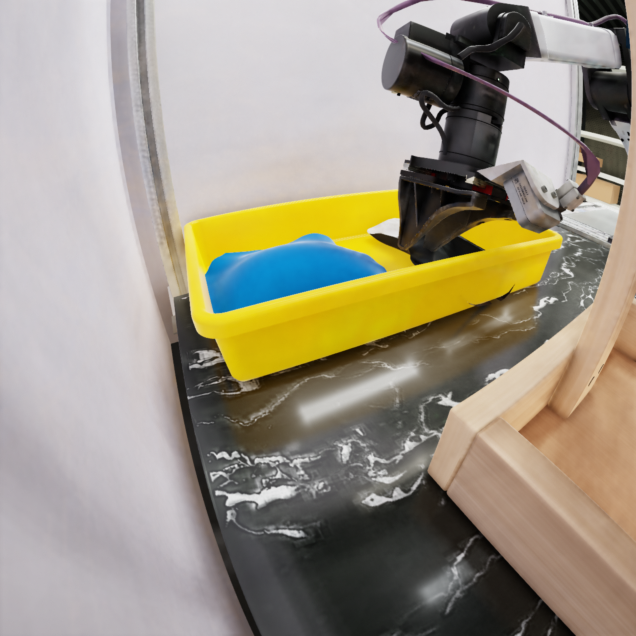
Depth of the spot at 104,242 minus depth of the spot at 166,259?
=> approx. -16.6 centimeters
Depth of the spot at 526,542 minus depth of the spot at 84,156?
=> approx. -5.5 centimeters
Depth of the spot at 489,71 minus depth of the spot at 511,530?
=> approx. 10.5 centimeters
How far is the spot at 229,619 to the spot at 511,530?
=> approx. 16.1 centimeters
